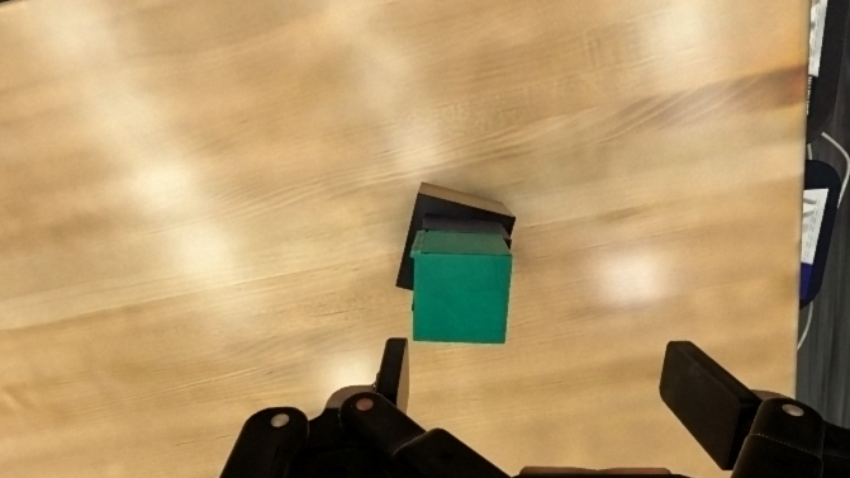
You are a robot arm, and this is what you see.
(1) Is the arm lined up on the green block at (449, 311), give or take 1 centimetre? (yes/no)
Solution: No
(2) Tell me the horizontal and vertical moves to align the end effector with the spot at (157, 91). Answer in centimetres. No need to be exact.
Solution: left by 24, up by 10
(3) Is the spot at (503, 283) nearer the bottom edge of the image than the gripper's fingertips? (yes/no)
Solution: No
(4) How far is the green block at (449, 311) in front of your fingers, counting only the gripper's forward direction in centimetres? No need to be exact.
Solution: 5
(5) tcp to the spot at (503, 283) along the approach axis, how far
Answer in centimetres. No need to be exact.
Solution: 5
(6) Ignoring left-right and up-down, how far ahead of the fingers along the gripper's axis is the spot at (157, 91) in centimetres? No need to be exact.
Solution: 21
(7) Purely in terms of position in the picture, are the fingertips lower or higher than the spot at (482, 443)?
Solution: Higher
